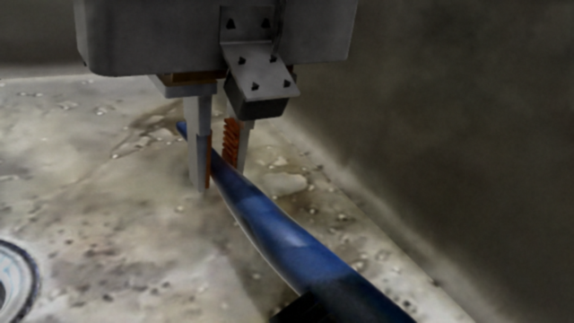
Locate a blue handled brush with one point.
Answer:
[278, 241]

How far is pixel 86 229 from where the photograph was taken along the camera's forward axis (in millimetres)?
281

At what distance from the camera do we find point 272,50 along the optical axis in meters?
0.233

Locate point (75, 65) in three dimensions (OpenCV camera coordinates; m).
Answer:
(-0.193, -0.088, 0.448)

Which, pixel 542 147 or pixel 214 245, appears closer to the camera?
pixel 542 147

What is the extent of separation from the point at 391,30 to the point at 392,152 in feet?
0.234

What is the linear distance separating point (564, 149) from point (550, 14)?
55mm

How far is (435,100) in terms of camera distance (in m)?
0.260

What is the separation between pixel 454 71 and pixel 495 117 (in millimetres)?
34

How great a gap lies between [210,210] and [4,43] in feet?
0.841

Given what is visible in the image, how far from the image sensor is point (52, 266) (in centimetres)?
25.5

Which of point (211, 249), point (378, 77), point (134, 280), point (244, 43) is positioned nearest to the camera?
point (244, 43)

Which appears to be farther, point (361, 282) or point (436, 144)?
point (436, 144)

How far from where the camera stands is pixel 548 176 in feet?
0.686

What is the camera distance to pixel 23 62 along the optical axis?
42.8cm

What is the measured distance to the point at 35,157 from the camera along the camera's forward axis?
334 millimetres

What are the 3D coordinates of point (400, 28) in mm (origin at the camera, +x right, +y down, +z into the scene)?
(64, -75, 277)

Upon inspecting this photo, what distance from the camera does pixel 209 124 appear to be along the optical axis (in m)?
0.259
